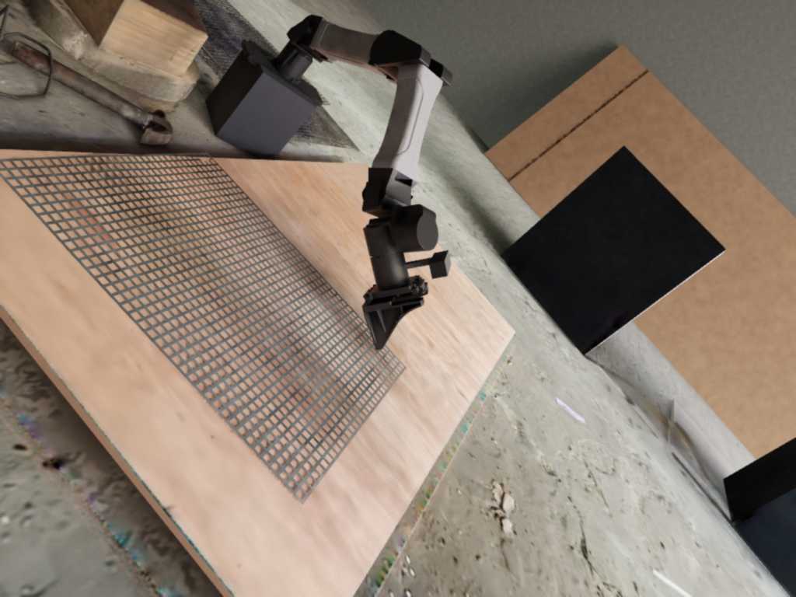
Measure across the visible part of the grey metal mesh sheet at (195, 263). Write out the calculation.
Physical size ≈ 52.3 cm
Opposite edges: (94, 154), (354, 435)
Size in the image = √((354 - 94)² + (435 - 154)²) = 383 px
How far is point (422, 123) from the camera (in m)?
0.97
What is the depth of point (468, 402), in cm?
112.9
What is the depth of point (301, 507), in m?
0.65
